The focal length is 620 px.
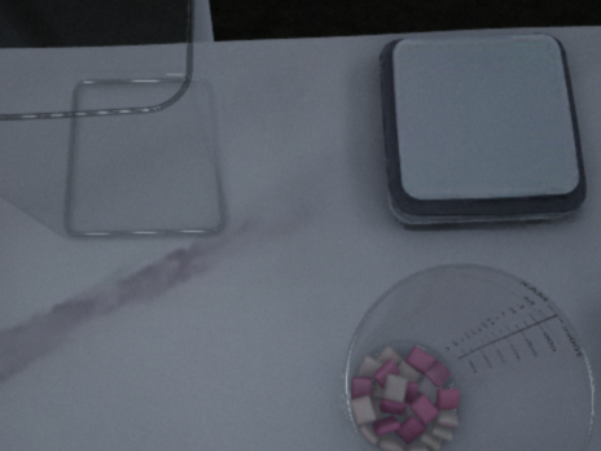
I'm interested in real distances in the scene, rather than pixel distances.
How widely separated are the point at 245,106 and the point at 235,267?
10.9 cm

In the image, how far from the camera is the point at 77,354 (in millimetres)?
365

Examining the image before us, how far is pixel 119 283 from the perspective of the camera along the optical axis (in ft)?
1.238

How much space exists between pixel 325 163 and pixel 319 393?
0.470 ft

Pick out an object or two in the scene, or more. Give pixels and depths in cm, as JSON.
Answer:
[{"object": "clear holder", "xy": [112, 52], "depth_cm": 39.3}]

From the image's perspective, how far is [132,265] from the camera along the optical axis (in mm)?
381

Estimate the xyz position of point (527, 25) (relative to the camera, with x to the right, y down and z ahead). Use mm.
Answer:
(453, -398, 1245)

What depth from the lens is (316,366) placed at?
1.184 ft

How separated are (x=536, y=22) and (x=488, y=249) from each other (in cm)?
102.5

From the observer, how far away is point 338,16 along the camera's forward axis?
1.256 meters

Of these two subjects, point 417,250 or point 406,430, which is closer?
point 406,430

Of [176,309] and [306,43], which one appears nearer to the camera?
[176,309]

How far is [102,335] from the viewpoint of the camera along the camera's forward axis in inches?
14.49

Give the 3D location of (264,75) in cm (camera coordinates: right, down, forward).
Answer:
(-2.4, -10.0, 41.8)

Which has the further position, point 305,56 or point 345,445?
point 305,56

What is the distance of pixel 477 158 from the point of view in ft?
1.209

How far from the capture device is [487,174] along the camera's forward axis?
36.6 cm

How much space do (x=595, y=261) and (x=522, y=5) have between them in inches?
40.54
